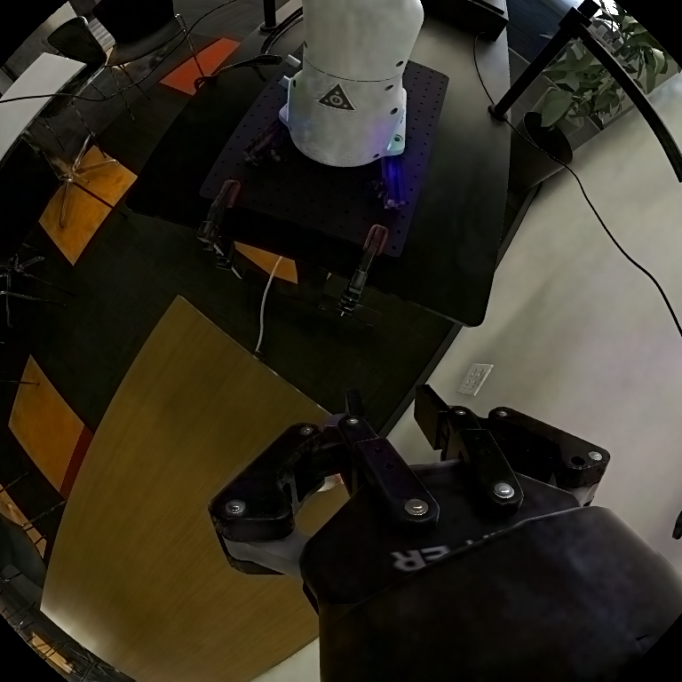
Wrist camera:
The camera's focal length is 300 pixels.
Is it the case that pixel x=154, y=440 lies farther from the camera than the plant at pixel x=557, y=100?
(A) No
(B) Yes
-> A
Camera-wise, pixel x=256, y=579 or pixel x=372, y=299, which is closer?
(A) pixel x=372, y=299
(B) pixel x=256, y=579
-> B
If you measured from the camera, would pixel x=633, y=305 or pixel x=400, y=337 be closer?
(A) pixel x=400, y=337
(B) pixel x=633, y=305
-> B
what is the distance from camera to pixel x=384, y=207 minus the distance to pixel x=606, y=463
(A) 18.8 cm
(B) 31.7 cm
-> B
